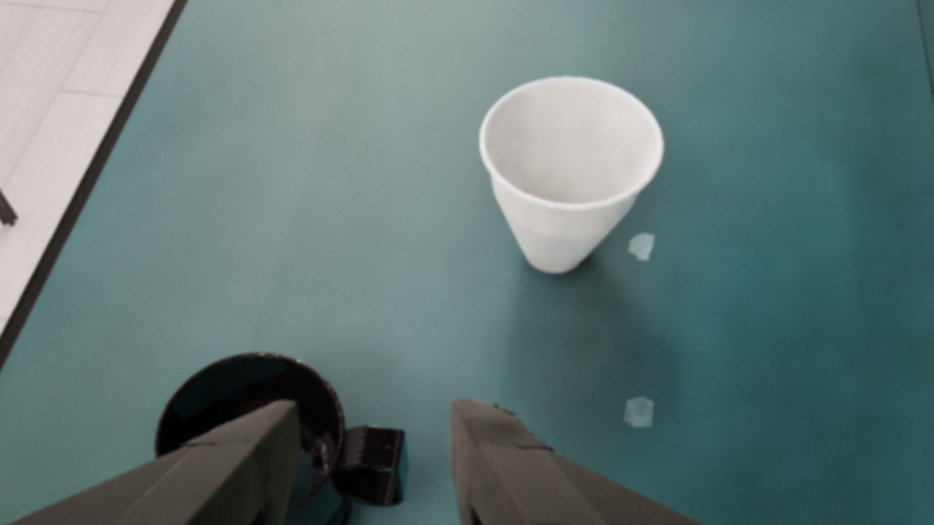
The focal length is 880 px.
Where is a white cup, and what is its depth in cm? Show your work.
Location: (576, 150)
Endpoints: (504, 216), (628, 92)
Apparent size = sqrt((628 - 504)^2 + (216 - 92)^2) = 175 px
Real size ≈ 8.0 cm
Distance = focal length * real size / apparent size = 880 * 8.0 / 175 = 40.2 cm
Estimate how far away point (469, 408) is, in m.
0.15
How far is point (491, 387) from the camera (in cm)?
41.7
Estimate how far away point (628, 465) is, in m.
0.39
